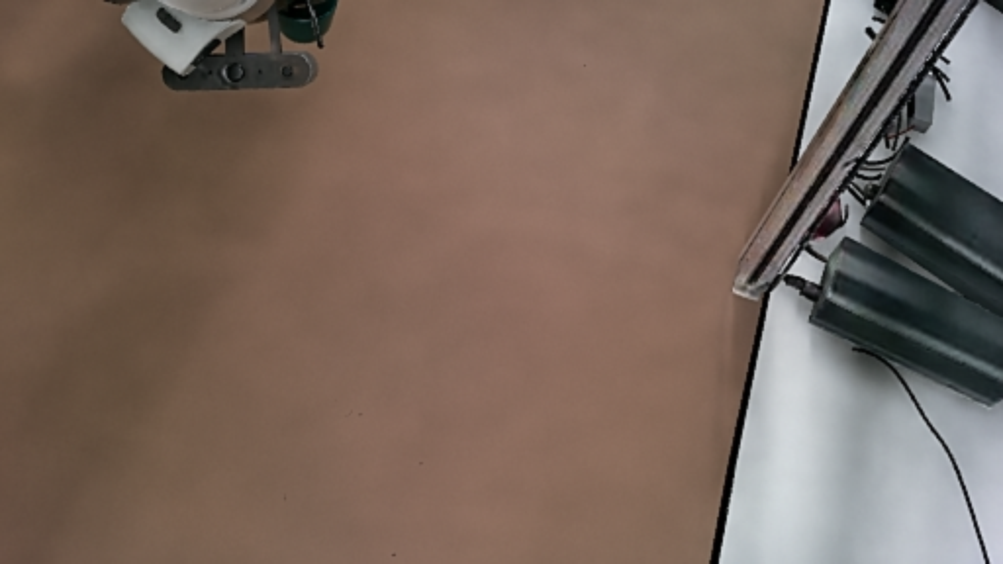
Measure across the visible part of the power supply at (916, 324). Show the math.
Physical size ≈ 10.6 cm
Edge pixels: (896, 365), (937, 284)
Size in the image = √((937 − 896)² + (365 − 284)²) = 91 px
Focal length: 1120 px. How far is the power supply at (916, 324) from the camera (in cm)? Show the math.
Depth = focal length × physical size / size in the image = 1120 × 10.6 / 91 = 130.5 cm
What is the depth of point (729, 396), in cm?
123.4
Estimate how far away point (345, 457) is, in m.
1.125
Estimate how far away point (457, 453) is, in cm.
114.7
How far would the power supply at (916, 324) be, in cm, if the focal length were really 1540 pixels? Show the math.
Depth = focal length × physical size / size in the image = 1540 × 10.6 / 91 = 179.4 cm
